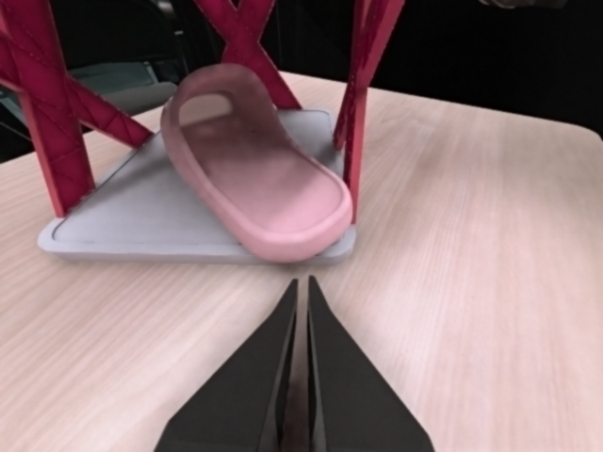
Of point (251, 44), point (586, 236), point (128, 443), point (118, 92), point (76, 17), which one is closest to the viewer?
point (128, 443)

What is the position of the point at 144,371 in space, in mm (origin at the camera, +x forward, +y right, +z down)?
(106, -85, 79)

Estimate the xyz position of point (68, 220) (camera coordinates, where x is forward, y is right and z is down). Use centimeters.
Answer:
(16.0, -19.0, -0.4)

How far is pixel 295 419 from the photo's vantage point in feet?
0.308

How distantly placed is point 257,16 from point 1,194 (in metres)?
0.330

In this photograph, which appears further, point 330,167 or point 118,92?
point 118,92

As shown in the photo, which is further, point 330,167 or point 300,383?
point 330,167

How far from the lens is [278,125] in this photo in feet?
0.567

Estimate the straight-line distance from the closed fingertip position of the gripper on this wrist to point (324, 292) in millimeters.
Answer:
28

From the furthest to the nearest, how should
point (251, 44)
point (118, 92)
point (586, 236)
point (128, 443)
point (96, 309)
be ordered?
point (118, 92), point (251, 44), point (586, 236), point (96, 309), point (128, 443)

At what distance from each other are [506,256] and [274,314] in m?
0.182

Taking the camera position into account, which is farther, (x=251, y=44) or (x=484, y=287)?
(x=251, y=44)

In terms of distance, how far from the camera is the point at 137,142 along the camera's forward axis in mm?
232

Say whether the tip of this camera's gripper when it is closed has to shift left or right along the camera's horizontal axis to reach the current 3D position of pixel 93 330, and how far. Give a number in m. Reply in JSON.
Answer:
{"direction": "left", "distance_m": 0.128}

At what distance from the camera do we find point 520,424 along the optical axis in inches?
3.63

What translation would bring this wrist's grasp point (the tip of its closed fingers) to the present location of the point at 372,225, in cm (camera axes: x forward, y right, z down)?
(5.8, 6.0, -3.4)

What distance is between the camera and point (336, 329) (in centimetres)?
6.3

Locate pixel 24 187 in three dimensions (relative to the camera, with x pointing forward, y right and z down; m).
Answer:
(0.205, -0.291, -0.040)

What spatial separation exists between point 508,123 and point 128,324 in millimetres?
491

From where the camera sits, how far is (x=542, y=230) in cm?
16.4

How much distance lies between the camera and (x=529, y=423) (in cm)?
9.2

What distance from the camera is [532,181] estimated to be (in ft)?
0.671

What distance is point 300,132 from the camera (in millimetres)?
253

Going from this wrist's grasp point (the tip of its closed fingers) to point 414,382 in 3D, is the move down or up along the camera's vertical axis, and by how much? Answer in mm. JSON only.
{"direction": "down", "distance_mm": 48}

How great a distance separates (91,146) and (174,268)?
0.254 m

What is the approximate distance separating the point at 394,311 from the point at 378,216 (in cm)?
8.2

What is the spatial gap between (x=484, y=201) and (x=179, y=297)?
27.2 cm
